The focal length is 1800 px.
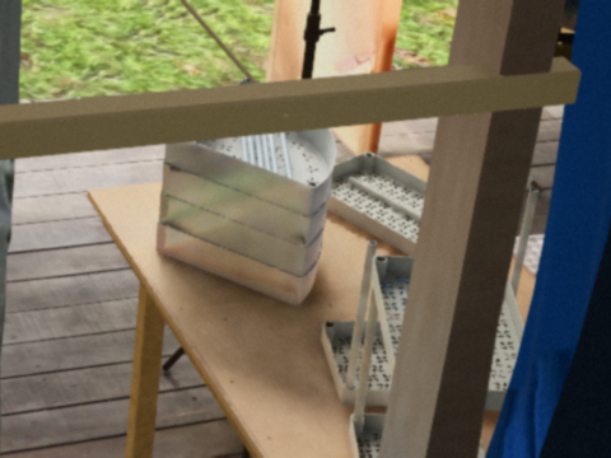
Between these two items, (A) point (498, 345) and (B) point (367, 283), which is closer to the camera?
(A) point (498, 345)

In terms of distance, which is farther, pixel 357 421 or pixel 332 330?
pixel 332 330

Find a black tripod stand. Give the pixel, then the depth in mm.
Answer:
(315, 23), 3167 mm

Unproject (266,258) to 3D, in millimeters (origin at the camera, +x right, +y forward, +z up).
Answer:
(-57, 2629, -44)

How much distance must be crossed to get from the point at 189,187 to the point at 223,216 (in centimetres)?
6.8

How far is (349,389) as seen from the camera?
7.948ft

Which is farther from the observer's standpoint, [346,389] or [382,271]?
[346,389]

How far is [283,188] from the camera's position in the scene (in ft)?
8.416

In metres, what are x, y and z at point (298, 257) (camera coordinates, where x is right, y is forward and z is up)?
(-0.010, 2.599, -0.041)

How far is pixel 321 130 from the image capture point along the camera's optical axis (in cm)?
273.7

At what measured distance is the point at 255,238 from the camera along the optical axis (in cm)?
262.4

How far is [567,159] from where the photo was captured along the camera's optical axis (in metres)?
1.617

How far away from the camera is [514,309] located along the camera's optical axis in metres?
2.197

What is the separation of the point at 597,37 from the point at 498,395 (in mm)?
595

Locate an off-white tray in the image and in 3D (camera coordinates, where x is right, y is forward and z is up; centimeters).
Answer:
[224,233], at (-11.9, 264.8, -0.7)

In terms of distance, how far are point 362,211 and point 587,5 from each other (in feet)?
4.512

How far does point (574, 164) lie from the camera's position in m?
1.620

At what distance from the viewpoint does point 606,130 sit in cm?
159.7

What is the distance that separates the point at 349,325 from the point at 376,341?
4.5 cm
